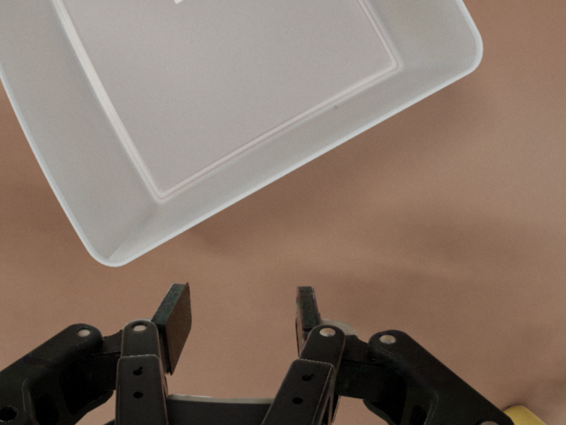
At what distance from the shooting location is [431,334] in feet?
1.074

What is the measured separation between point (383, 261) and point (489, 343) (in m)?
0.164

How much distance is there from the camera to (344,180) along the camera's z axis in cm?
28.7

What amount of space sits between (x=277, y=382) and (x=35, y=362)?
0.281 meters

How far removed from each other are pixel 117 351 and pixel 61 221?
22.9cm

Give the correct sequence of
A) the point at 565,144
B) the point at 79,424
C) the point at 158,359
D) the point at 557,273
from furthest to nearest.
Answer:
the point at 79,424 > the point at 557,273 > the point at 565,144 > the point at 158,359

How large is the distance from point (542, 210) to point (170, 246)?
0.337 meters

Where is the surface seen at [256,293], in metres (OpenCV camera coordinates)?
(-0.022, 0.067, 0.309)

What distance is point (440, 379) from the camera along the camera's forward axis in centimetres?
8.9

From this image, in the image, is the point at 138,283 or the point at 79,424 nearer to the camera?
the point at 138,283

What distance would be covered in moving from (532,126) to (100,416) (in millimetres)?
525

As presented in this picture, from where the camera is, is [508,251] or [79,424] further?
[79,424]

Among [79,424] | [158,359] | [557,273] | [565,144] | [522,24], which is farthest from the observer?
[79,424]

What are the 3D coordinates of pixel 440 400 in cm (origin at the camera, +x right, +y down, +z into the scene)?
(3.9, 4.7, 8.1)

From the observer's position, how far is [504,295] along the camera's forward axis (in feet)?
1.053

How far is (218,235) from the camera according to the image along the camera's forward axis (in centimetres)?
29.5

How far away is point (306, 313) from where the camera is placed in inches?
5.33

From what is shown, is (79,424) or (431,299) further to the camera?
(79,424)

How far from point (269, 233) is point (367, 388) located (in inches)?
7.58

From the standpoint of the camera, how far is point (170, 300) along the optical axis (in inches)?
5.52

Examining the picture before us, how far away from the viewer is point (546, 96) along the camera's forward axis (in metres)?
0.273

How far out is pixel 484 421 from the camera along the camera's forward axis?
7.1cm

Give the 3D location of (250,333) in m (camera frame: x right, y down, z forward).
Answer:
(-0.029, 0.106, 0.319)
